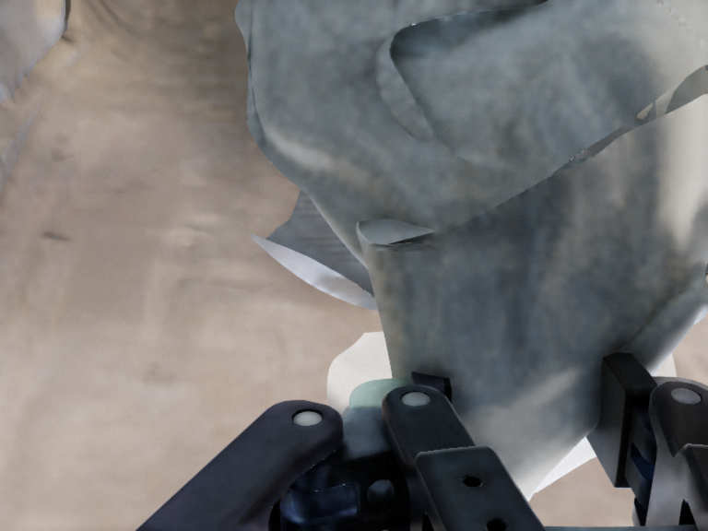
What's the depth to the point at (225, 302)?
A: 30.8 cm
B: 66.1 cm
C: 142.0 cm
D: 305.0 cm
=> A
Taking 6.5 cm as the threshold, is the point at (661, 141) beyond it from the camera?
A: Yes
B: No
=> A
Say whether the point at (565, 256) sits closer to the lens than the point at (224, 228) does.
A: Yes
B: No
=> A
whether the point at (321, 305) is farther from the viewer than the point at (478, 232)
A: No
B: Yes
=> B
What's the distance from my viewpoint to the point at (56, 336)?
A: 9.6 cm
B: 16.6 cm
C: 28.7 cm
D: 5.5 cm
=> C
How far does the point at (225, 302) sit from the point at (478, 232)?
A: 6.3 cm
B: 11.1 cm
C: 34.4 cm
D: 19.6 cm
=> D
